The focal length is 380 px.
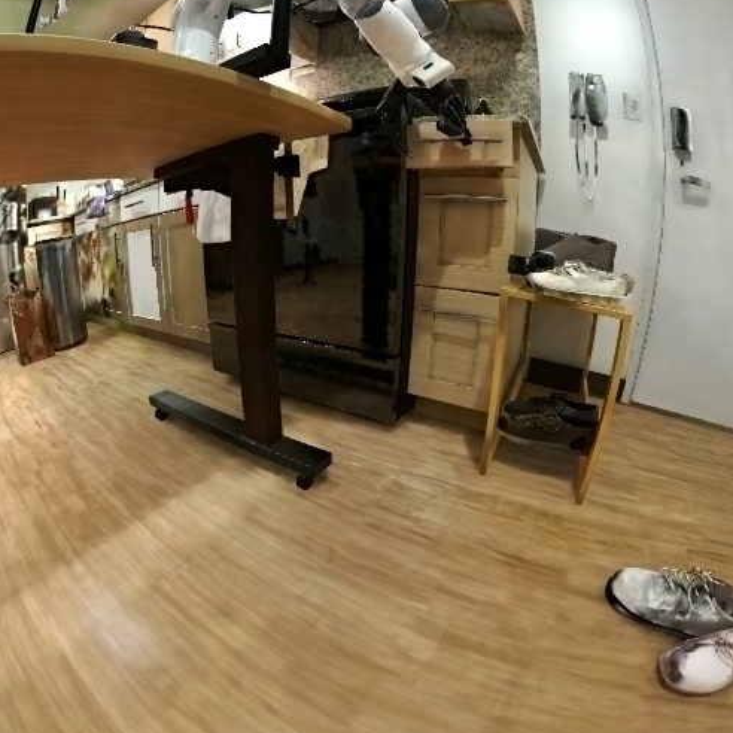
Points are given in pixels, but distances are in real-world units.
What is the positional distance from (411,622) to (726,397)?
4.922 ft

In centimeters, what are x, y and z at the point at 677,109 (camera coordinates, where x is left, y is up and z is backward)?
(-113.1, 94.4, -81.7)

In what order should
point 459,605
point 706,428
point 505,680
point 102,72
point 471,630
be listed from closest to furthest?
point 102,72 → point 505,680 → point 471,630 → point 459,605 → point 706,428

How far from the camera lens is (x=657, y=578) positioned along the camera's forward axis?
0.445m

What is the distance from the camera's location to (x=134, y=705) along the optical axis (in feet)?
0.969

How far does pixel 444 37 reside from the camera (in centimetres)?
114.2

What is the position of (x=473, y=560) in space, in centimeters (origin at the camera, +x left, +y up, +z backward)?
(-20.1, -35.8, -62.0)

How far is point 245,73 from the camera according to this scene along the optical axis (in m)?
0.388

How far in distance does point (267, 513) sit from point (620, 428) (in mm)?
1156

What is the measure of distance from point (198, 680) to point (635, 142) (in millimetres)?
1877

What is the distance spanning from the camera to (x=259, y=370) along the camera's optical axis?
782 mm

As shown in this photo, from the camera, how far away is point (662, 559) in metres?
0.555

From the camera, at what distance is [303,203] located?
958mm

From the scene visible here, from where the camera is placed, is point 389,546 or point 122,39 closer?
point 122,39

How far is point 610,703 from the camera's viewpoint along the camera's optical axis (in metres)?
0.307

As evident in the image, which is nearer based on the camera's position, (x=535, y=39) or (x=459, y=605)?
(x=459, y=605)

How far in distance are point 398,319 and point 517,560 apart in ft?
2.044
